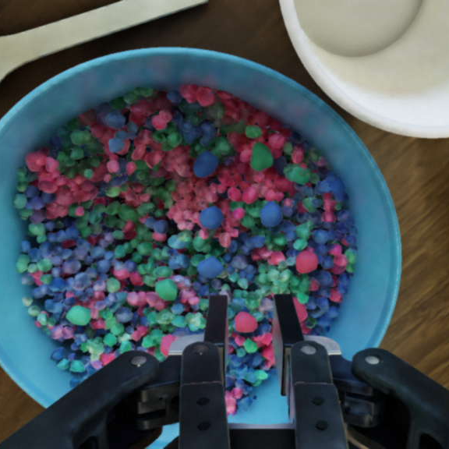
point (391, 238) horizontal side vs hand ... right
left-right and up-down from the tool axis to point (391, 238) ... 2.1in right, 1.2in up
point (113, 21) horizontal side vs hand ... left
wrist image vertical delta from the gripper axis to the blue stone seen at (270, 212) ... 1.4in up
